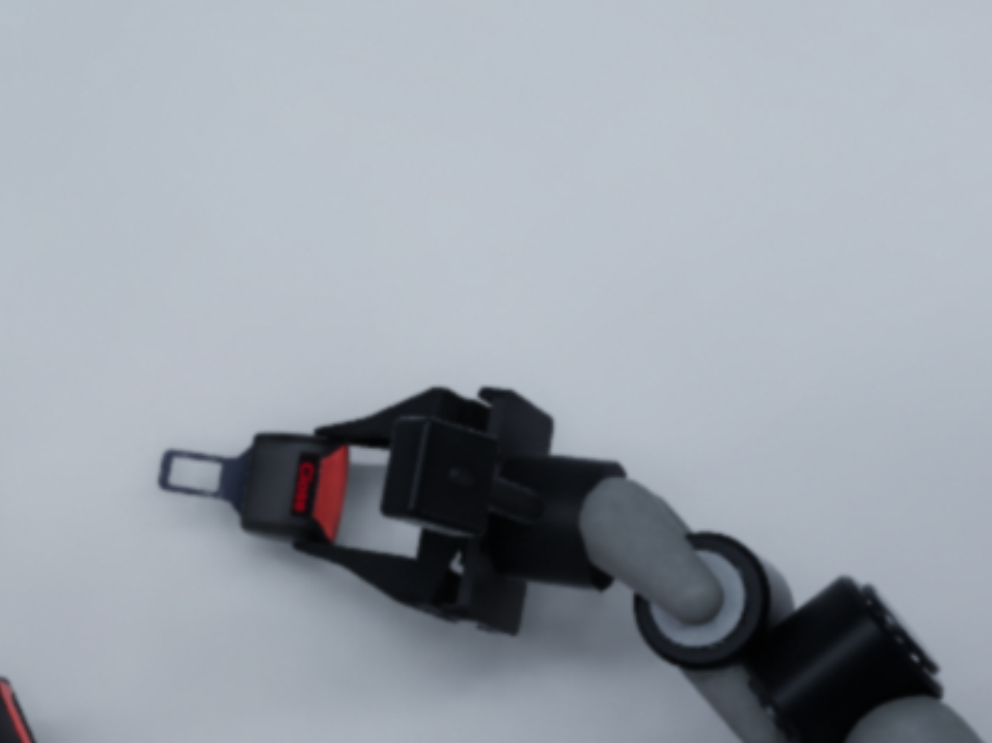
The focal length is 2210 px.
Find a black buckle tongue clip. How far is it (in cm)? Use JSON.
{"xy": [298, 468], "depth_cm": 100.7}
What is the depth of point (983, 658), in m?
1.039
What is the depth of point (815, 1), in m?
1.088
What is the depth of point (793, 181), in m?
1.075
